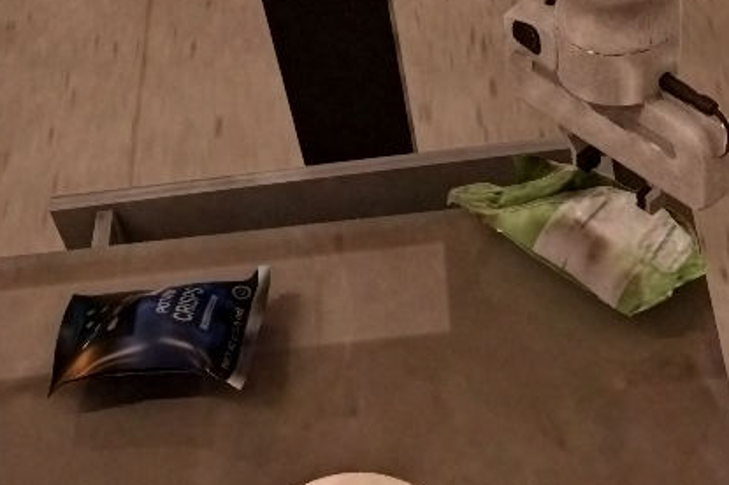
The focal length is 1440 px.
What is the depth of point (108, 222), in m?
1.44
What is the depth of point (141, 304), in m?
1.10
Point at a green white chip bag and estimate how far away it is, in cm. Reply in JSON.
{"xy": [562, 208], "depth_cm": 113.7}
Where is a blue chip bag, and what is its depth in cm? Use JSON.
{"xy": [195, 311], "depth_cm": 109.7}
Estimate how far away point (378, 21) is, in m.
1.67
